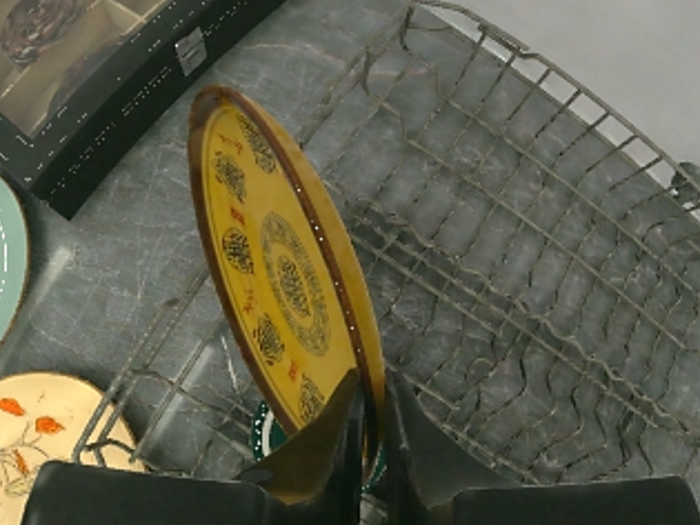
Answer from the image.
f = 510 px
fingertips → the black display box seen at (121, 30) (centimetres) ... 36.3
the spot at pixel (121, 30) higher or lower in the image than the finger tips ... higher
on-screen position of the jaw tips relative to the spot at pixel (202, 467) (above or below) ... above
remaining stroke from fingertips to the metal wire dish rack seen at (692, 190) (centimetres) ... 24.0
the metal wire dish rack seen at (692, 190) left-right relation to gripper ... right
